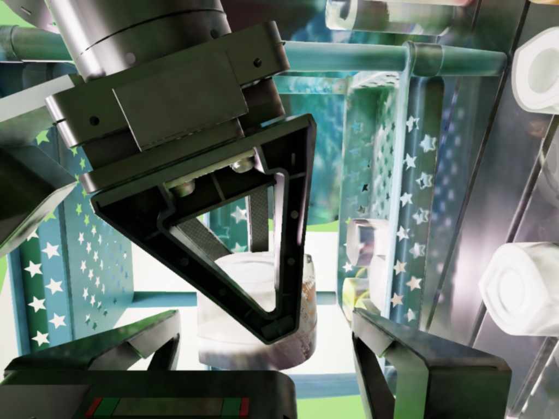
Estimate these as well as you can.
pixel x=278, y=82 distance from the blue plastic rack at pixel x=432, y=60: 8 in.
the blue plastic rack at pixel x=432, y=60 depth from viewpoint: 11 in.
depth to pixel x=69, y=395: 4 in.
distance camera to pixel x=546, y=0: 8 in.
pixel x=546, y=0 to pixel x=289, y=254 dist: 8 in.
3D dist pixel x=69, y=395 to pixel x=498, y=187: 12 in.
